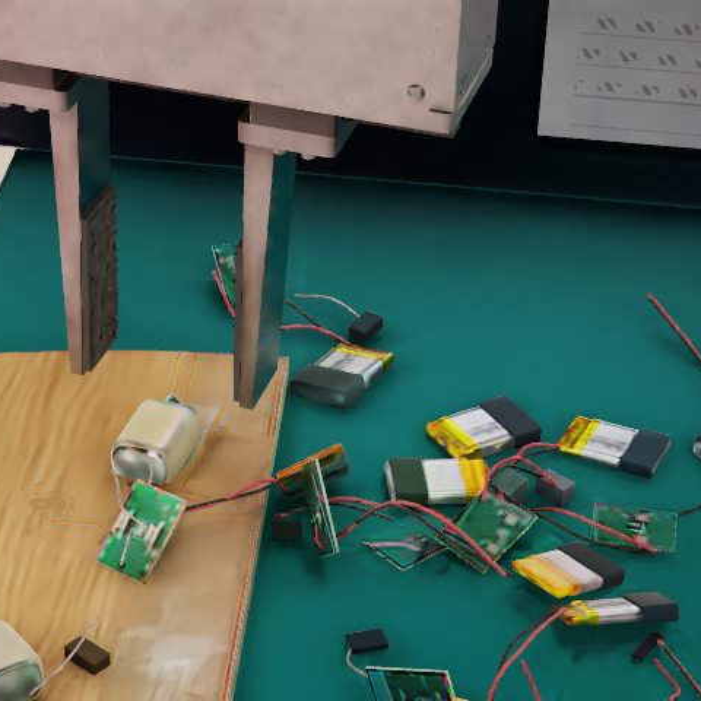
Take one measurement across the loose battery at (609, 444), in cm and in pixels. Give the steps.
True size ≈ 3.1 cm
Edges: (565, 433), (662, 457)
Size in pixels = √((662 - 565)² + (457 - 433)²) = 100 px
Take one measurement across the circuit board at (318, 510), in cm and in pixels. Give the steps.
True size ≈ 2.7 cm
Edges: (308, 463), (329, 554)
Size in pixels = √((329 - 308)² + (554 - 463)²) = 93 px
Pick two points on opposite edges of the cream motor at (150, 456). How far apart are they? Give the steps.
True size ≈ 2.1 cm
Edges: (118, 437), (177, 472)
Size in pixels = √((177 - 118)² + (472 - 437)²) = 69 px
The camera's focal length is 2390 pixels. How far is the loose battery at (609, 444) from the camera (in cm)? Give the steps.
Distance = focal length · true size / size in pixels = 2390 · 3.1 / 100 = 74.1 cm
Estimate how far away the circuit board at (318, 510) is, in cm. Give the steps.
Distance = focal length · true size / size in pixels = 2390 · 2.7 / 93 = 69.4 cm
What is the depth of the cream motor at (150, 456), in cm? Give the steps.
Distance = focal length · true size / size in pixels = 2390 · 2.1 / 69 = 72.7 cm
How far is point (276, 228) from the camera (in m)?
0.658
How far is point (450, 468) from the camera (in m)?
0.721
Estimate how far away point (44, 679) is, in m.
0.633
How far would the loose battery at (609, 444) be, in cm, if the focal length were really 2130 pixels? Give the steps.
Distance = focal length · true size / size in pixels = 2130 · 3.1 / 100 = 66.0 cm
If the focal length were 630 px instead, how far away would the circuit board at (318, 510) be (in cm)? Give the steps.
Distance = focal length · true size / size in pixels = 630 · 2.7 / 93 = 18.3 cm
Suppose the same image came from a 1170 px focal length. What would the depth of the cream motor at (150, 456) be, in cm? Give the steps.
Distance = focal length · true size / size in pixels = 1170 · 2.1 / 69 = 35.6 cm
